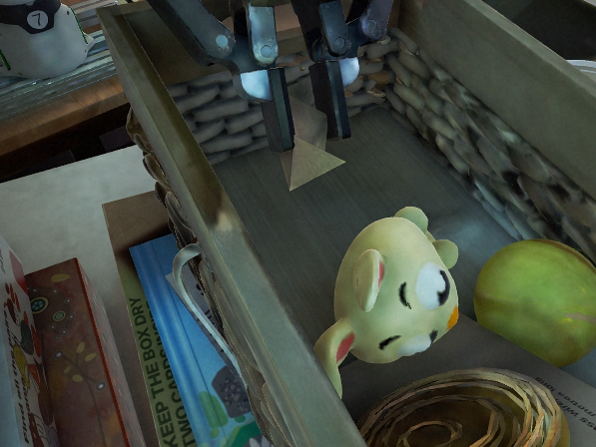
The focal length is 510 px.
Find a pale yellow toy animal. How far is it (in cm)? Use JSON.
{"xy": [392, 283], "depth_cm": 19.2}
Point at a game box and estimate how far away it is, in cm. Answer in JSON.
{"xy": [169, 416], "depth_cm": 24.3}
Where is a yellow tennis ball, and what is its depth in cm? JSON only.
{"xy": [541, 298], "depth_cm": 22.4}
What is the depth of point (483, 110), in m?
0.30
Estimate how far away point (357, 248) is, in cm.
20.9
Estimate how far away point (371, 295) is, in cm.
15.5
